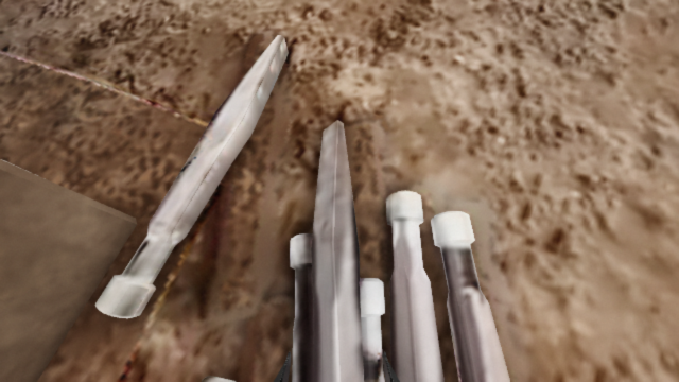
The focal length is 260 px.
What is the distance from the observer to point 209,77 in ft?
0.668

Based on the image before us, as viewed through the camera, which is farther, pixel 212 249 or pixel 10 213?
pixel 212 249

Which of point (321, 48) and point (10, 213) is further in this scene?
point (321, 48)

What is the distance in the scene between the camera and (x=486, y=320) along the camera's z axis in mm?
122

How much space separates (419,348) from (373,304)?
0.026 m

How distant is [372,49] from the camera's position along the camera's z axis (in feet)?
0.686

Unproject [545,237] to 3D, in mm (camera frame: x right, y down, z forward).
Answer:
(121, 27, 154)

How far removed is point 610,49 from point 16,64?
0.460 metres

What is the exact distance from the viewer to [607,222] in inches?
6.17

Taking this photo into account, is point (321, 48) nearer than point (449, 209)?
No

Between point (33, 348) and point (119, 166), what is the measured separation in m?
0.104

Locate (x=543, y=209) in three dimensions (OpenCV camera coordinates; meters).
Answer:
(0.125, 0.011, 0.160)

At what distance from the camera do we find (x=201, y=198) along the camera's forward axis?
15.3 centimetres

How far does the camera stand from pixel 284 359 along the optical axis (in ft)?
0.431

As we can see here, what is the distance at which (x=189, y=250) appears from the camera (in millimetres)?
153

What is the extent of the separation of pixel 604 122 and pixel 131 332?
315 millimetres

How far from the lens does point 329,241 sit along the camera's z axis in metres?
0.125
